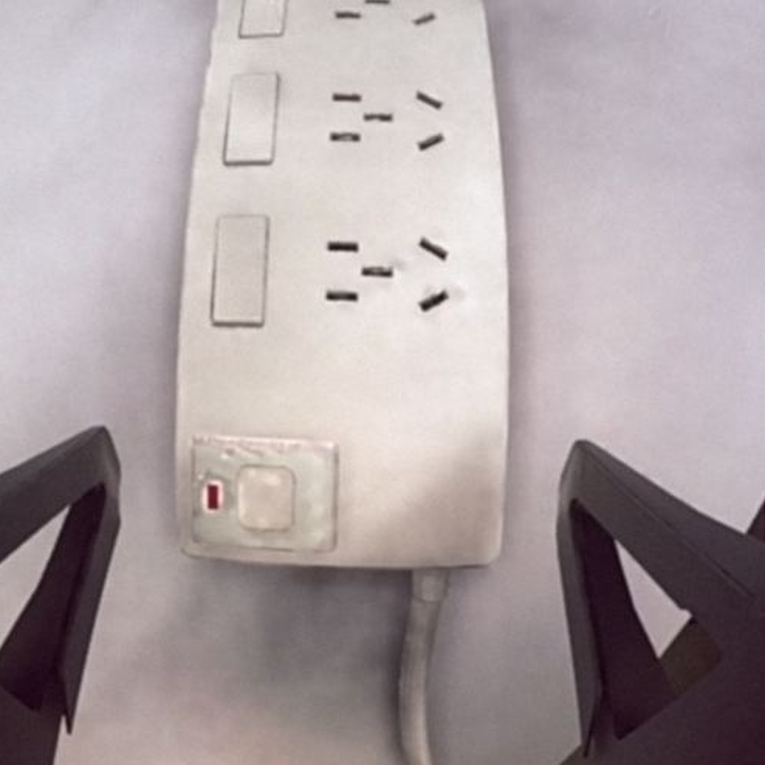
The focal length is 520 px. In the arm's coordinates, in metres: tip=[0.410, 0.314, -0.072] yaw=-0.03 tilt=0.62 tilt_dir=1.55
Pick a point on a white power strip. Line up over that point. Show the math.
White power strip: at (377, 13)
Where the gripper would land: (338, 450)
Error right in the picture ≈ 0.009 m
Error up in the picture ≈ 0.128 m
Picture right, in the arm's axes = (cos(yaw), sin(yaw)) = (cos(-0.03), sin(-0.03)) = (1.000, -0.030)
Picture up, in the arm's axes = (-sin(yaw), cos(yaw)) = (0.030, 1.000)
Move = error right · picture right + error up · picture up = 0.009 · (1.000, -0.030) + 0.128 · (0.030, 1.000) = (0.013, 0.128) m
Goal = tip + move = (0.410, 0.314) + (0.013, 0.128) = (0.423, 0.442) m
Length of the move = √(0.013² + 0.128²) = 0.129 m
Lined up before the move (within 0.02 m)? 0.129 ≥ 0.02, so no
